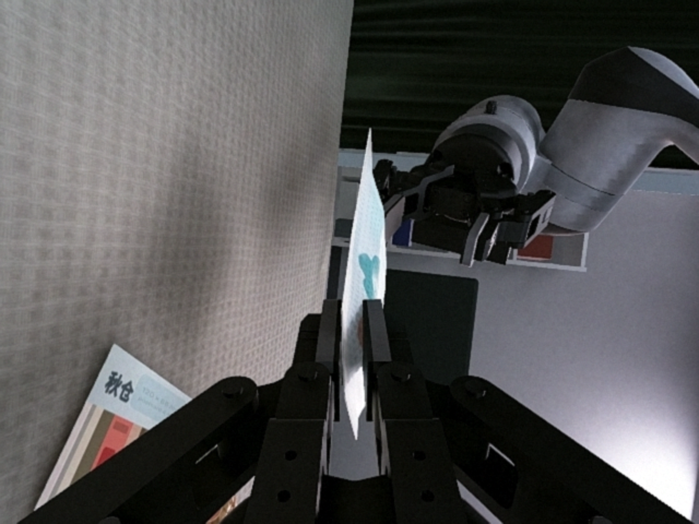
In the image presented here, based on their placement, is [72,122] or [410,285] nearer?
[72,122]

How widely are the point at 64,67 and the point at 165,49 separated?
0.223 ft

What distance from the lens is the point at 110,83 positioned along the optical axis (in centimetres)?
19.7

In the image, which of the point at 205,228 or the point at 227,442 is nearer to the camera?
the point at 227,442

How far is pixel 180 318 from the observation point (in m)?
0.272

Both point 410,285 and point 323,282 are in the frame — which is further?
point 410,285

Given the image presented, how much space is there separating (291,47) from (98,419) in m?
0.328

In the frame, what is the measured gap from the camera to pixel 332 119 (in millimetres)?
564

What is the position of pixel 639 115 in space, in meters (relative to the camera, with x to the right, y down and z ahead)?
(0.245, -0.124, 0.389)

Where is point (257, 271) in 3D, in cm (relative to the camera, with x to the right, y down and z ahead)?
(-7.6, 0.8, 38.0)

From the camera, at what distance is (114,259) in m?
0.211

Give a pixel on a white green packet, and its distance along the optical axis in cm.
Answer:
(370, 218), 17.7 cm

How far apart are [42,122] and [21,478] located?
13.3 centimetres

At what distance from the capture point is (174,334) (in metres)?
0.267

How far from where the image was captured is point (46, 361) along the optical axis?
18.0 cm

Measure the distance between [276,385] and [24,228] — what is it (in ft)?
0.372

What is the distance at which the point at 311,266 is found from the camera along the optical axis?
54.4 cm

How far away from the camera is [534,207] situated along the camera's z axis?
0.986ft
